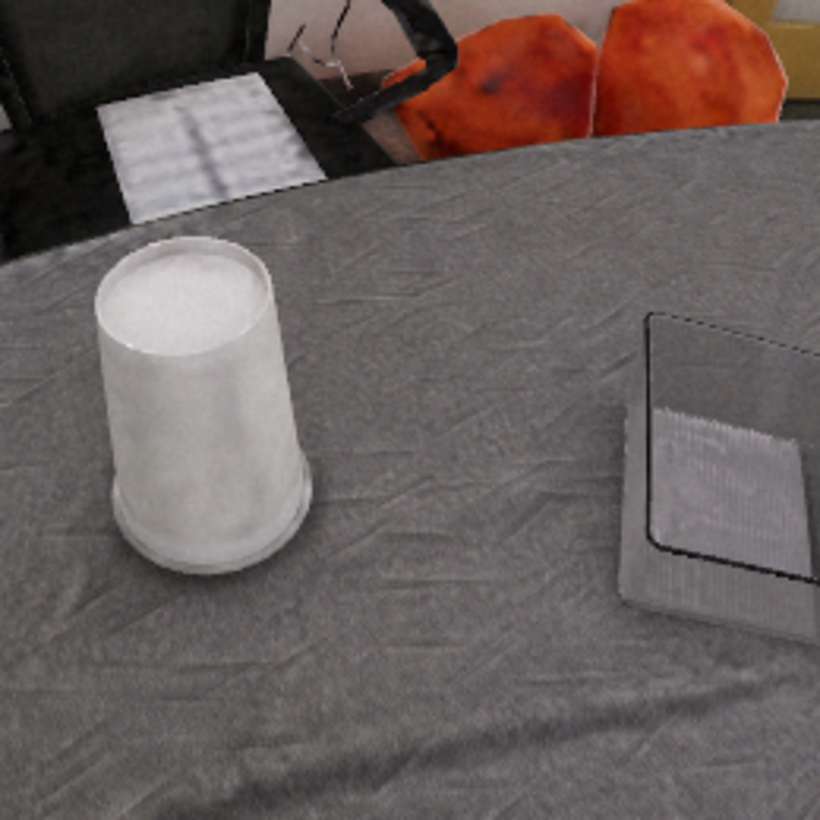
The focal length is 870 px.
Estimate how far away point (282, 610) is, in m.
0.355
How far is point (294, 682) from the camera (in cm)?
33.7
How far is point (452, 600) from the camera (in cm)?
35.7
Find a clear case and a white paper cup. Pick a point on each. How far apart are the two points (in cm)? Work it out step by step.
Clear case: pixel (742, 531), depth ≈ 36.9 cm
White paper cup: pixel (209, 345), depth ≈ 27.8 cm
Gap in the image plane ≈ 24.0 cm
Depth gap = 36.9 - 27.8 = 9.1 cm
Distance = √(gap in the image plane² + depth gap²) = √(24.0² + 9.1²) = 25.7 cm
